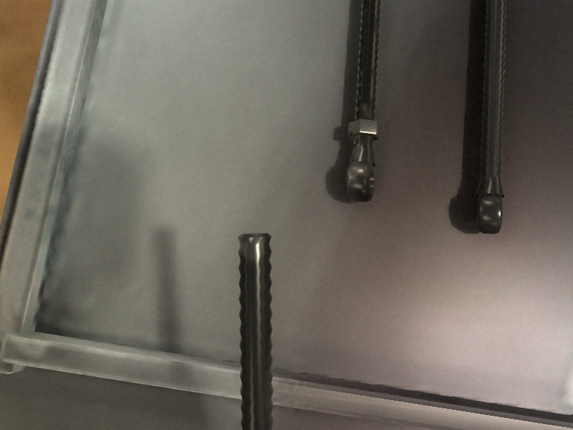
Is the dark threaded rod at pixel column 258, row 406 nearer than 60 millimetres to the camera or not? No.
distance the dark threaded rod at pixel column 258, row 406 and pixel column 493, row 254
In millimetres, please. 90
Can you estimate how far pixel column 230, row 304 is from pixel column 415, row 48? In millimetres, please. 92
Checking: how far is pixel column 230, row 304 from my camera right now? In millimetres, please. 139
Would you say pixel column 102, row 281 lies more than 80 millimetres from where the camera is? Yes.
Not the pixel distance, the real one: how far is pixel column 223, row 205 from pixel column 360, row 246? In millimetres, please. 40
